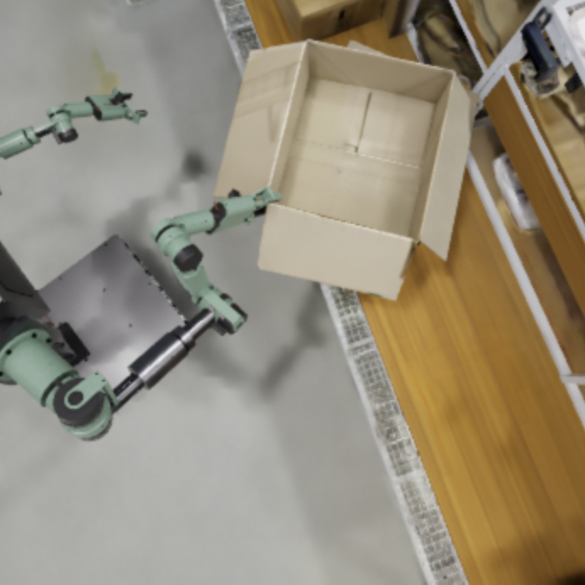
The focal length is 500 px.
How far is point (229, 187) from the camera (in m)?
1.299
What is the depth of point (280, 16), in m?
1.841
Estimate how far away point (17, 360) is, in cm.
102.3
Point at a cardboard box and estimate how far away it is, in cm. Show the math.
Pixel: (377, 138)
Endpoints: (225, 142), (459, 193)
Span in pixels = √((459 − 225)² + (193 − 142)²) = 239 px
Physical span ≈ 63.7 cm
Distance from the camera = focal length × physical span ÷ span in pixels = 500 × 63.7 ÷ 239 = 133.3 cm
